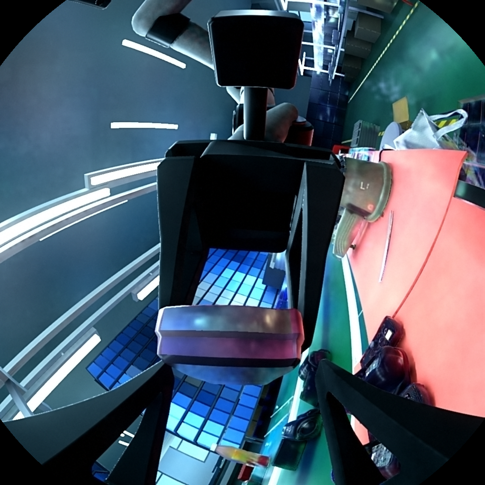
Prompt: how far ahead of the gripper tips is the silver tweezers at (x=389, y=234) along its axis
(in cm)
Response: 23.4 cm.

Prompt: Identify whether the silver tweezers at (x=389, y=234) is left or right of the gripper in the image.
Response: Right.

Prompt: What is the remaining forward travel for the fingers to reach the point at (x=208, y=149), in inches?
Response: 1.6 in.

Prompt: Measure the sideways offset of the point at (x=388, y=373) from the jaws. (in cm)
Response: 14.5 cm right.

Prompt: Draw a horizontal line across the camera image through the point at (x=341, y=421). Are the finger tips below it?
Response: No.

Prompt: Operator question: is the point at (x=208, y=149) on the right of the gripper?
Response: No.

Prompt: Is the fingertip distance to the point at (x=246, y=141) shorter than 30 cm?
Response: Yes.

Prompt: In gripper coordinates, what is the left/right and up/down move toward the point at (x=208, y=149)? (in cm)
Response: 1.9 cm left, 9.7 cm up.

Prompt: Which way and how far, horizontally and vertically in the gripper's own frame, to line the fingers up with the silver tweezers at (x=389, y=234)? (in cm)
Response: 25.7 cm right, 2.3 cm up.

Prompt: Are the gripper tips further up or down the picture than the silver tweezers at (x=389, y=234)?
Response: Down.

